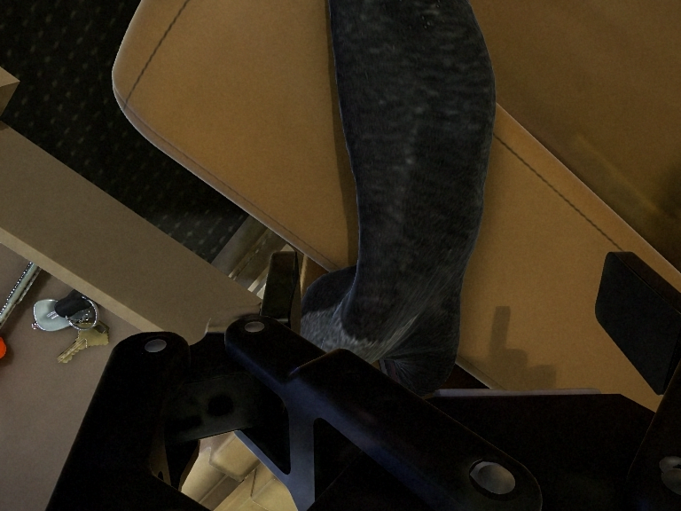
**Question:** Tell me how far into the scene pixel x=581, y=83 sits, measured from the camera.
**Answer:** Roughly 18.0in

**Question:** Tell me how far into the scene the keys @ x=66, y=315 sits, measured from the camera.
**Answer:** Roughly 16.6in

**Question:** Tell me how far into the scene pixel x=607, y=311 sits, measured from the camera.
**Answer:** Roughly 6.2in

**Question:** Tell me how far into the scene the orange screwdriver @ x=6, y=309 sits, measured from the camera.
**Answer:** Roughly 16.1in

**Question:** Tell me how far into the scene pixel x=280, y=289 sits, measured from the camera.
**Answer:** Roughly 5.3in

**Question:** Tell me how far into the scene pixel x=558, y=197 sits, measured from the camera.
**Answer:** Roughly 9.6in

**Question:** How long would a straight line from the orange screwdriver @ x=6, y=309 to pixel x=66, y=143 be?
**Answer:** Roughly 23.6in

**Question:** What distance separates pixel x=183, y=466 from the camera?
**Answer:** Roughly 4.4in

